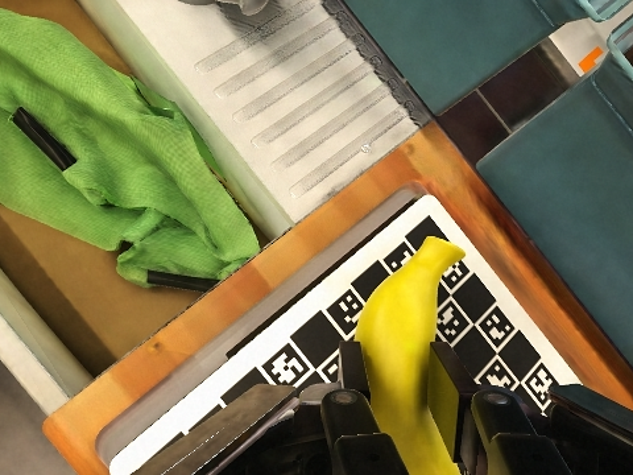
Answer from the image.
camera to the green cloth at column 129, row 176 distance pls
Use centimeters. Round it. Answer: 34 cm
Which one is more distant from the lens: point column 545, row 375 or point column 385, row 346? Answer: point column 545, row 375
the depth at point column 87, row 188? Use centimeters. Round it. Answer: 32 cm
